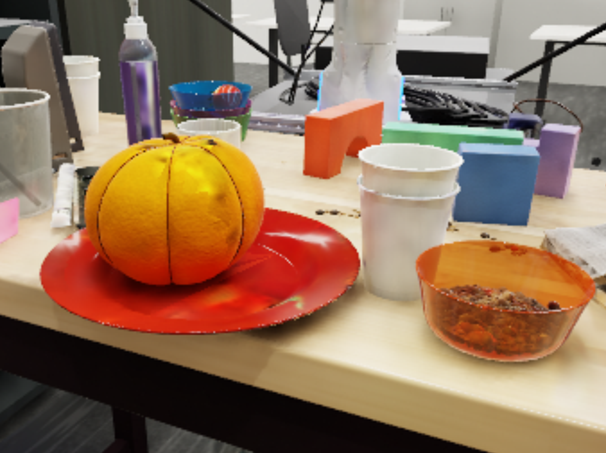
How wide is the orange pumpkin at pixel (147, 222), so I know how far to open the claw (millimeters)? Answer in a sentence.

I'd say 138 mm.

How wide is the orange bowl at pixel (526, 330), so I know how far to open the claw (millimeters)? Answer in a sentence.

I'd say 111 mm.

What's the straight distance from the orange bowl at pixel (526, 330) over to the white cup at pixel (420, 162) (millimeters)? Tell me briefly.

Just about 180 mm.

